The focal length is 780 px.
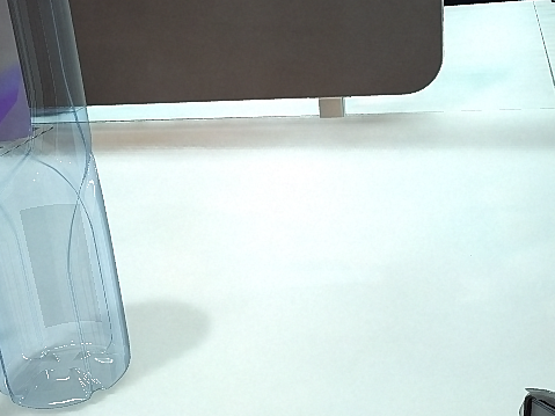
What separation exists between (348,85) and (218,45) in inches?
5.15

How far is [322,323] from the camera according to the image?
382 mm

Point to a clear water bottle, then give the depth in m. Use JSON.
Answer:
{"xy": [7, 226], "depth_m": 0.296}

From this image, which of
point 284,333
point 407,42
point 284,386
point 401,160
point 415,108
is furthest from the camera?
point 415,108

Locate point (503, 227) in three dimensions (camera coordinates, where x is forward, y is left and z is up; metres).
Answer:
(0.470, -0.133, -0.012)

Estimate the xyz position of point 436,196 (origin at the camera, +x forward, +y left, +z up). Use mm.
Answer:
(528, -106, 8)

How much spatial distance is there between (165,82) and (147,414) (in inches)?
19.75

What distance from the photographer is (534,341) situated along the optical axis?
1.157 ft

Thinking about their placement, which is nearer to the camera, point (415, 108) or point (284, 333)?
point (284, 333)

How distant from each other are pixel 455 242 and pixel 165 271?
16.9 cm

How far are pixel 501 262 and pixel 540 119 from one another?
11.18 inches

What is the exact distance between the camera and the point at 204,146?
27.32 inches

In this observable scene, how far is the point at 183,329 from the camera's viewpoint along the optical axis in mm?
387

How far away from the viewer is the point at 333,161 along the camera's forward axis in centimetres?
61.8

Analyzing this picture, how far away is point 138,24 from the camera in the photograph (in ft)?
2.49

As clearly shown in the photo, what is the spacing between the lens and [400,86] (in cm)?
71.6

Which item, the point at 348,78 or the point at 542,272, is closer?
the point at 542,272

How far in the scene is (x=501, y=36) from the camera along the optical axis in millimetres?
1052
